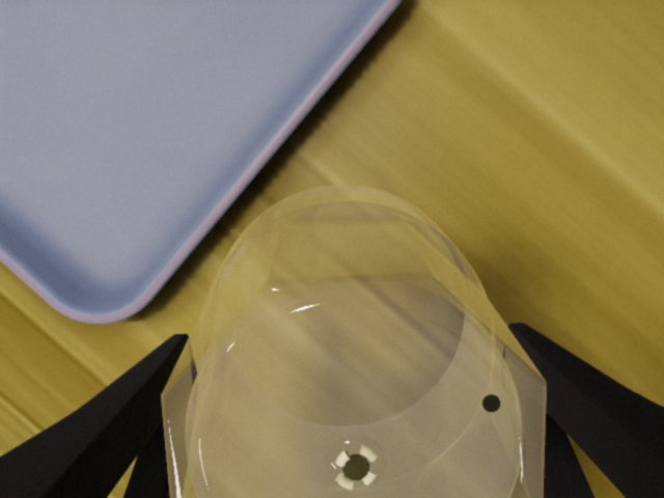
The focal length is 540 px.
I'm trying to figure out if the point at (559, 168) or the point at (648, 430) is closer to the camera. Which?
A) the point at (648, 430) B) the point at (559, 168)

A

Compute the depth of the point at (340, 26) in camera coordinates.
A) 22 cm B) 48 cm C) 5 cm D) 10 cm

A

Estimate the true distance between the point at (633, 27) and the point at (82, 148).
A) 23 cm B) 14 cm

A

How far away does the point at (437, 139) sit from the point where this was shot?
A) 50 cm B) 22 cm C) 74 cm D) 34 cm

B

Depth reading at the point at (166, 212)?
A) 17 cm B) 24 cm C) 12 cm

B

